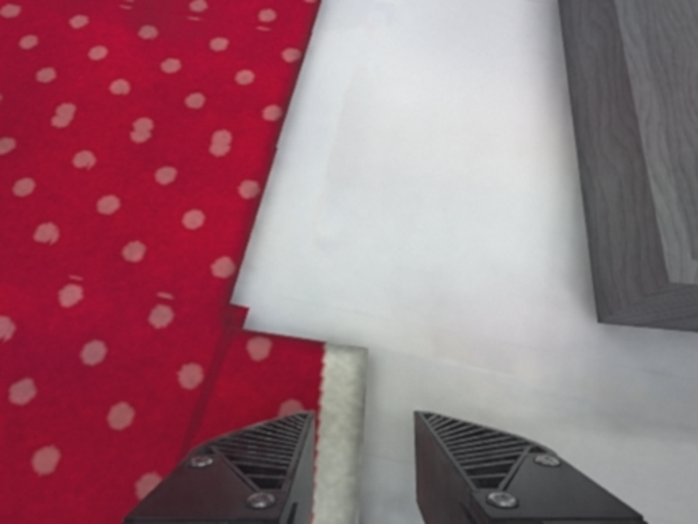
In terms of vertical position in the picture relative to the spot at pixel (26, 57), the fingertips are further down.
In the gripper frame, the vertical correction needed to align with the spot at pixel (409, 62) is 162 millimetres up.
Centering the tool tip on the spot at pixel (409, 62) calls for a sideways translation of 25 millimetres right.
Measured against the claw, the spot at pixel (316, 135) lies left.
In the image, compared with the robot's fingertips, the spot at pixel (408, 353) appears higher.
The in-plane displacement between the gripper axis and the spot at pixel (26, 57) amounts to 158 millimetres left and 160 millimetres up.
